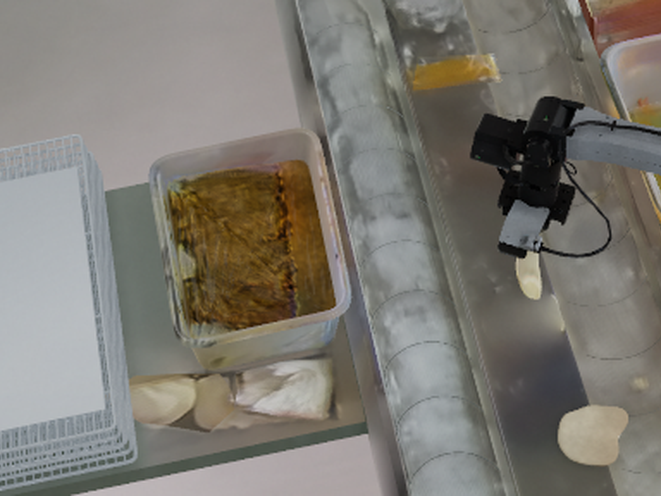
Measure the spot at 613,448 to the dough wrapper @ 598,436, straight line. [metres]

0.03 m

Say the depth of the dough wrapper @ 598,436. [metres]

2.61 m

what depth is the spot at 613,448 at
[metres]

2.60 m

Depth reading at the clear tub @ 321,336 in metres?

2.77 m

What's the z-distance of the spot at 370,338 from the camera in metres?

2.76 m

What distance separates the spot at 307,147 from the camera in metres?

2.95 m

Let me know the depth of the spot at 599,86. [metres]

3.02 m

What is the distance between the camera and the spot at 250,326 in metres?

2.77 m

